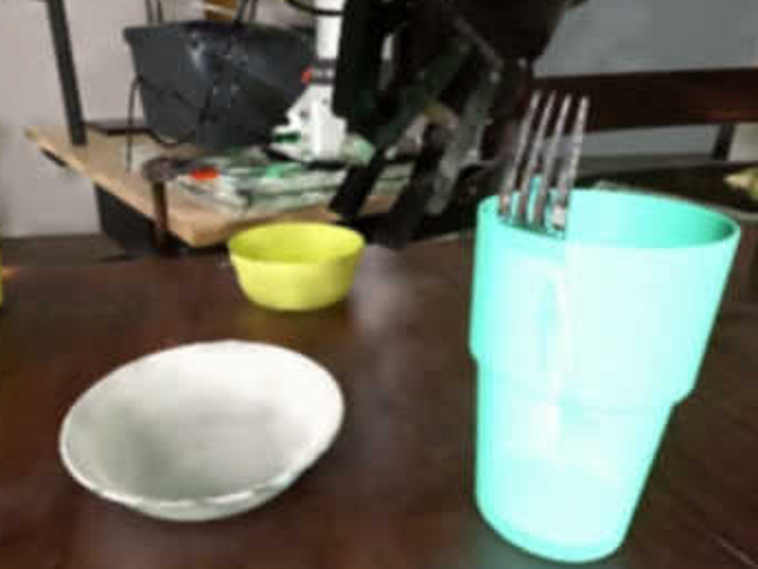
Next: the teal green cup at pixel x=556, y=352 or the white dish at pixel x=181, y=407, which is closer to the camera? The teal green cup
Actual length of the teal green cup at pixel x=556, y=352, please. Approximately 6.2 inches
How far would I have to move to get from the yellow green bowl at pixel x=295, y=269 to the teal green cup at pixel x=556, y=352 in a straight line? Approximately 10.5 inches
